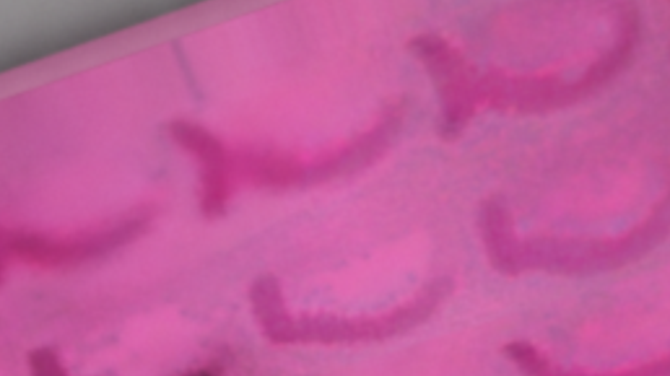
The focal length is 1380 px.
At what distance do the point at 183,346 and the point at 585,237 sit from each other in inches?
2.08

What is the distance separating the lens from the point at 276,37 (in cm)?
15.9

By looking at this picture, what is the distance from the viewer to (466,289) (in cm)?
17.7

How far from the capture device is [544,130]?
168 millimetres

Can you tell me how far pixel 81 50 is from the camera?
0.164 metres

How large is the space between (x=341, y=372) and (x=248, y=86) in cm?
4.3

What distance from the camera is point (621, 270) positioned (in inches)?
7.01

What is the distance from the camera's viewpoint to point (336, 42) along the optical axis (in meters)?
0.160

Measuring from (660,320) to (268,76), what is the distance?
0.203 ft

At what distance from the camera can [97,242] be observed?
16.9 cm

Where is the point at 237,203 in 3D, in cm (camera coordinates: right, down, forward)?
(-1.2, 0.2, 16.8)

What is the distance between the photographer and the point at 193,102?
16.2 centimetres

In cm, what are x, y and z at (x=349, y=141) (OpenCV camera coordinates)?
(0.2, -0.6, 16.6)

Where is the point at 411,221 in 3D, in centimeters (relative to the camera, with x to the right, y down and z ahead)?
(0.9, 0.4, 17.2)

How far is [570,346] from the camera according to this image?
183 mm
